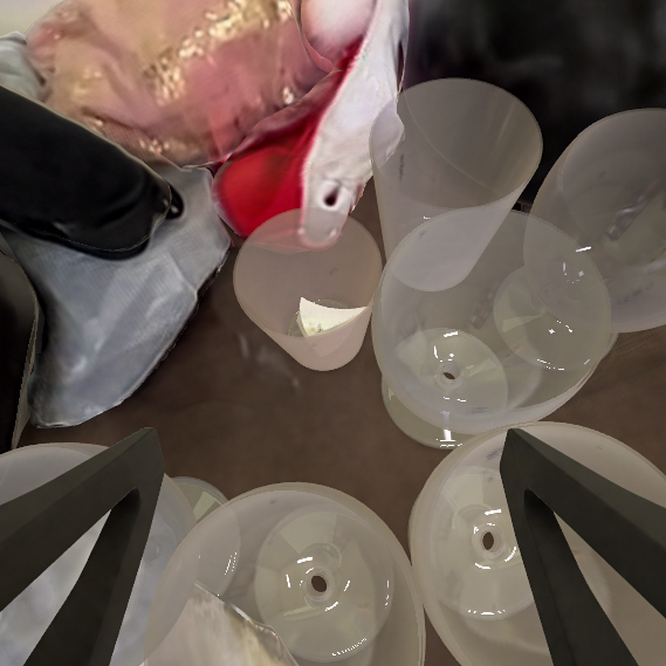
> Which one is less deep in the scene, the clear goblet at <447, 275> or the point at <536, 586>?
point at <536, 586>
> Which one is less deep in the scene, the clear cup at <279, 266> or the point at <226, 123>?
clear cup at <279, 266>
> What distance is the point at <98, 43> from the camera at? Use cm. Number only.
25.2
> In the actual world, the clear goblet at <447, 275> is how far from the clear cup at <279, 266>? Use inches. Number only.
3.2
